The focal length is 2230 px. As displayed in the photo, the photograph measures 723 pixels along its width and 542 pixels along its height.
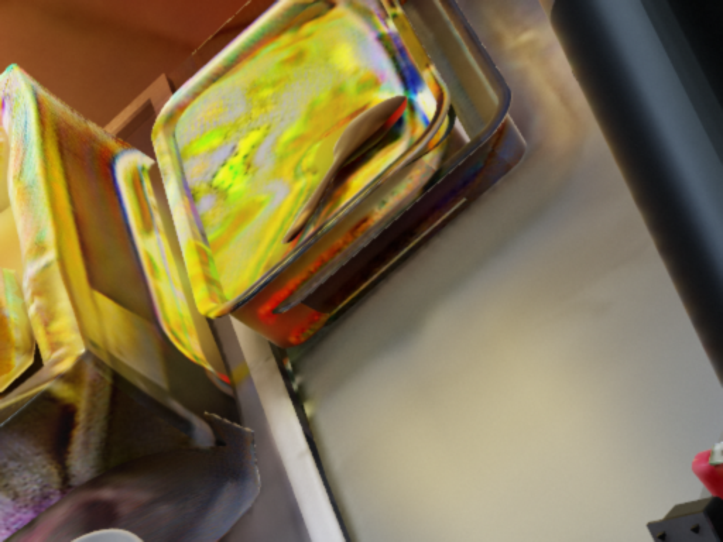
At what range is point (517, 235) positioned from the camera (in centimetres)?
127.5

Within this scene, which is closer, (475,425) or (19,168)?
(475,425)

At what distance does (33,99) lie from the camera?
5.038ft

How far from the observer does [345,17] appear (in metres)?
1.496

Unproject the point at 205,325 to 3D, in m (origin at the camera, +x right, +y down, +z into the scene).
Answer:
(-0.099, 0.035, 1.423)

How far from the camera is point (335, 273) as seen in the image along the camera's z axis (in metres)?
1.330

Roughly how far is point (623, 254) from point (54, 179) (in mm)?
430

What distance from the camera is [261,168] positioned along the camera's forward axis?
143.0 centimetres

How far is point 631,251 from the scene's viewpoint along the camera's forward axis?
3.899ft

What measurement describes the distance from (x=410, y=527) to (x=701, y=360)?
0.600 ft

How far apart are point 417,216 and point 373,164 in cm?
4.1

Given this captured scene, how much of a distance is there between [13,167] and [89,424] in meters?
0.276

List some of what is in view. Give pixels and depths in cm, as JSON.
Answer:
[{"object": "scoop", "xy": [360, 134], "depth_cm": 133.6}]

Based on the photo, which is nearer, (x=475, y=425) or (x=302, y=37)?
(x=475, y=425)

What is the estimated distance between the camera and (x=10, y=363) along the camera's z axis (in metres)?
1.366

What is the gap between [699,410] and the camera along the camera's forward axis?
1068mm

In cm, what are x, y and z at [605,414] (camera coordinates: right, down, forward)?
(12.2, 7.2, 111.5)

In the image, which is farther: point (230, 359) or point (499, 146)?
point (230, 359)
